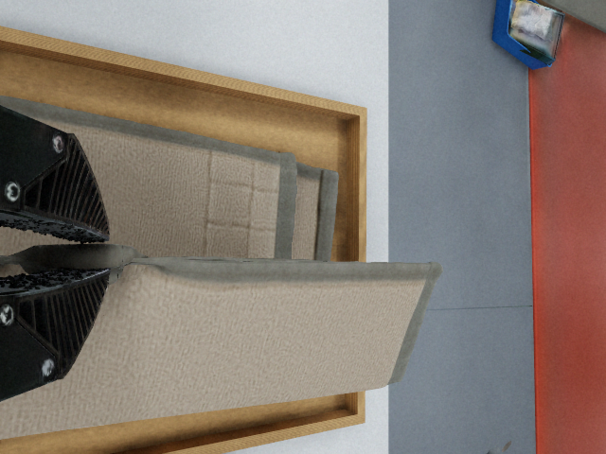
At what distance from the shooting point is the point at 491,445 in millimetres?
1791

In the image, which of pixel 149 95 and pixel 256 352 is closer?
pixel 256 352

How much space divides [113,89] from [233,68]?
0.317 ft

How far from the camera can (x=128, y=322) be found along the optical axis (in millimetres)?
219

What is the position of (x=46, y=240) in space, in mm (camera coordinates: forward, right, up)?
(303, -150, -8)

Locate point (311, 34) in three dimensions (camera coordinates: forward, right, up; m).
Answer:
(0.439, 0.008, 0.163)

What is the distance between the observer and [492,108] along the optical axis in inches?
74.20

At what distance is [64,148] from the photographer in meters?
0.15

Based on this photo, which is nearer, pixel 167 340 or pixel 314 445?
pixel 167 340

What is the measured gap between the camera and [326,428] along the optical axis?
0.40m

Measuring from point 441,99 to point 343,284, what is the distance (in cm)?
159.0

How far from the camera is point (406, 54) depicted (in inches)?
64.73

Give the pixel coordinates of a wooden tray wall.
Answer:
(117,63)

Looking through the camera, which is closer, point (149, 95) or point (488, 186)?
point (149, 95)

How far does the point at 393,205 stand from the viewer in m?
1.58

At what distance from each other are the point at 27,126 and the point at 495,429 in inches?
77.61

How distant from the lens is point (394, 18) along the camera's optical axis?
1621mm

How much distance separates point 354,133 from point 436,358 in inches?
54.09

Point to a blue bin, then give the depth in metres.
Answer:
(498, 37), 1.869 metres
